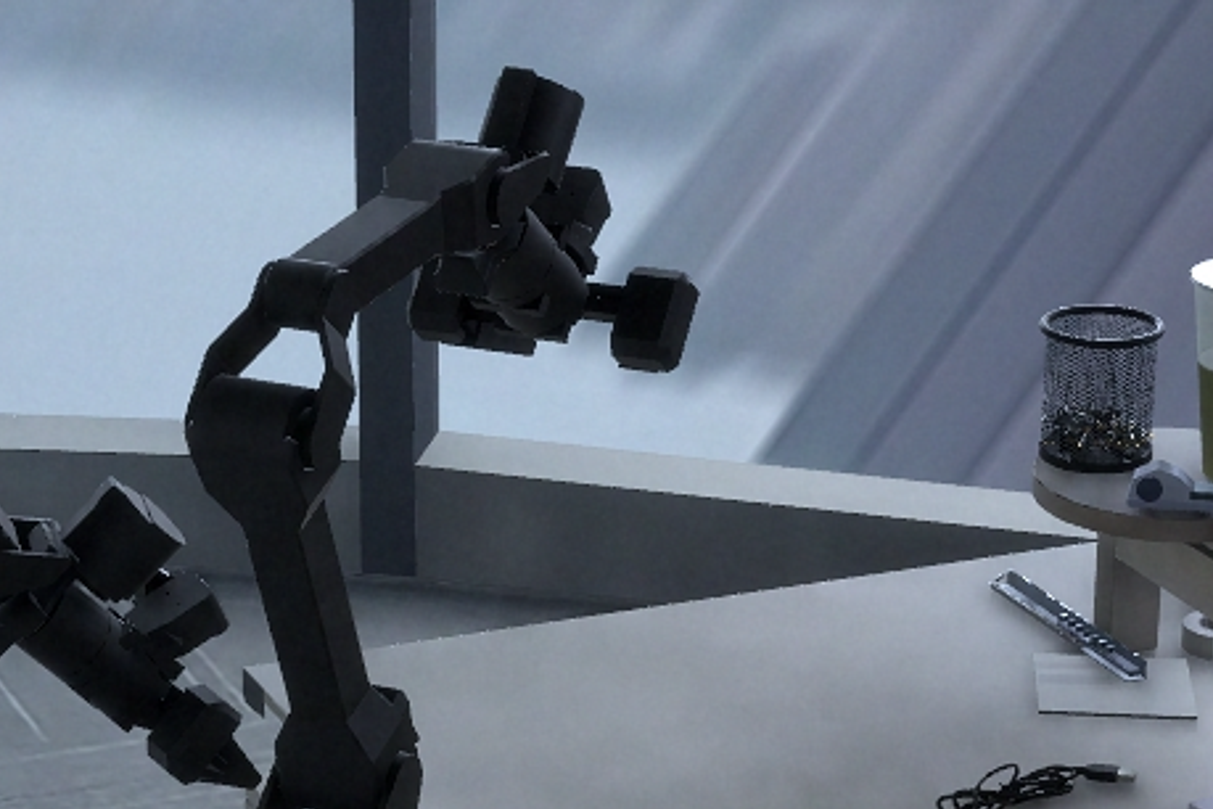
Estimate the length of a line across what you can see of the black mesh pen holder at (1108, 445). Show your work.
Real span ≈ 7.4 cm
Edges: (1046, 388), (1154, 388)
Span in the image = 1154 − 1046 = 108 px
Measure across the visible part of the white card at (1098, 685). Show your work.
Real span ≈ 10.8 cm
Edges: (1036, 683), (1191, 690)
Span in the image = √((1191 − 1036)² + (690 − 683)²) = 155 px
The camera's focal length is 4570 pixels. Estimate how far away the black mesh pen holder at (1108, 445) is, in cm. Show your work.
Distance from the camera = focal length × real span / span in the image = 4570 × 7.4 / 108 = 313.1 cm
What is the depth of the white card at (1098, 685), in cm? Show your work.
Distance from the camera = focal length × real span / span in the image = 4570 × 10.8 / 155 = 318.4 cm
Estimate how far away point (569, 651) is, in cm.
328.5
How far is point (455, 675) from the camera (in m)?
3.245
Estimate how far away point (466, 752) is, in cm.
311.5
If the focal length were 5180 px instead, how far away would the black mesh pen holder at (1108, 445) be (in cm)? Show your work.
Distance from the camera = focal length × real span / span in the image = 5180 × 7.4 / 108 = 354.9 cm
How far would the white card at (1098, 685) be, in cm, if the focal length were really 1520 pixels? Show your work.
Distance from the camera = focal length × real span / span in the image = 1520 × 10.8 / 155 = 105.9 cm
